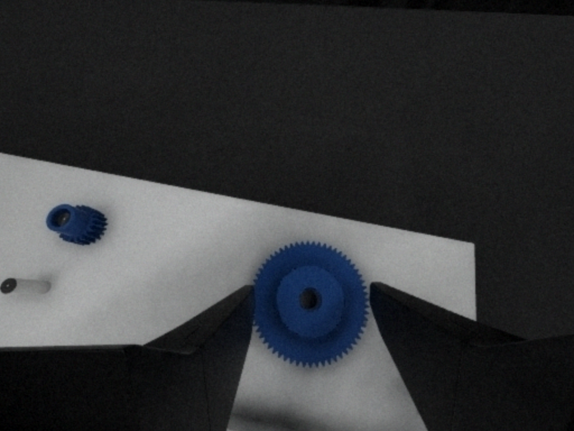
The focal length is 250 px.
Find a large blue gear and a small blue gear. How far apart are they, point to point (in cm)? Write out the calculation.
Large blue gear: pixel (346, 295), depth ≈ 12.9 cm
Small blue gear: pixel (76, 231), depth ≈ 13.8 cm
Difference in the image plane ≈ 15.3 cm
Depth difference = 13.8 - 12.9 = 0.9 cm
Distance = √(difference in the image plane² + depth difference²) = √(15.3² + 0.9²) = 15.3 cm
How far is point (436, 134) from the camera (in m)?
0.18
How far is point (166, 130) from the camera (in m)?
0.18
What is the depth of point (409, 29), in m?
0.21
